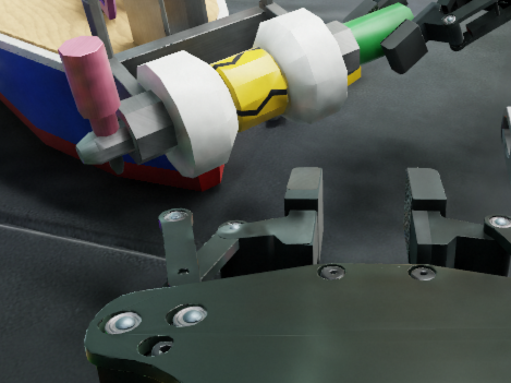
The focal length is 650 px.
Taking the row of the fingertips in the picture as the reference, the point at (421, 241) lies below it.
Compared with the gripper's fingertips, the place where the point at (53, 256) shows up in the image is lower.
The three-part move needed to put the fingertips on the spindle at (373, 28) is 0.01 m right, 0.02 m up and 0.15 m forward.
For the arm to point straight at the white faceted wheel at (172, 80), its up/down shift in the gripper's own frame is 0.01 m up.
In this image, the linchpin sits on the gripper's left.
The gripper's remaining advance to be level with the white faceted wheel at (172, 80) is 0.08 m.
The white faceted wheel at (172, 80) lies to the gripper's left.
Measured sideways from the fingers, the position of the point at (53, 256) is 0.16 m left.
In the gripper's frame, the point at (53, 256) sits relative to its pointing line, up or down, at 0.10 m down.
